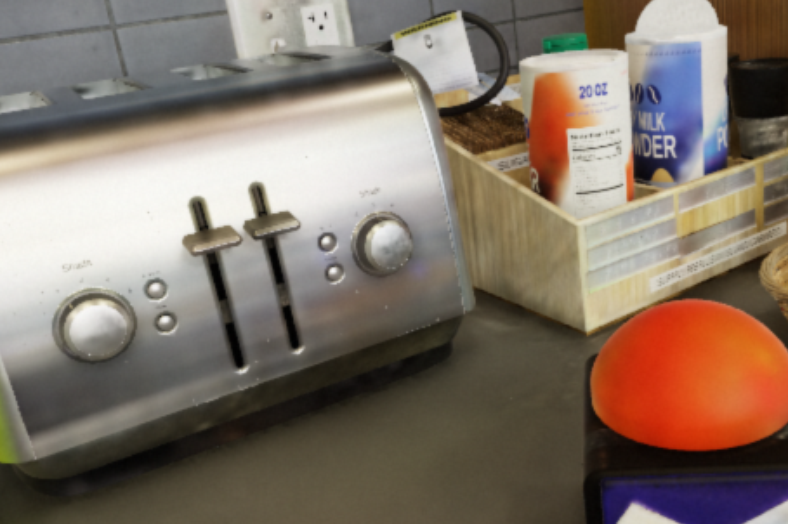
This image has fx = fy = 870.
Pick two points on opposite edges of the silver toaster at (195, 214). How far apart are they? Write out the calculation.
Actual size ≈ 23.5 cm
Opposite edges: (172, 69), (232, 440)
Size in the image = sqrt((232 - 172)^2 + (440 - 69)^2) = 376 px
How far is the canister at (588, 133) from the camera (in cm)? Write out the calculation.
Actual size ≈ 7.5 cm
Opposite edges: (526, 136), (631, 131)
Size in the image = sqrt((631 - 526)^2 + (136 - 131)^2) = 105 px
Depth = focal length * actual size / size in the image = 870 * 7.5 / 105 = 62.1 cm
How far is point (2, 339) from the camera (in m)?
0.446
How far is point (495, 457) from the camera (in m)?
0.493
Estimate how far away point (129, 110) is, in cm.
49.0
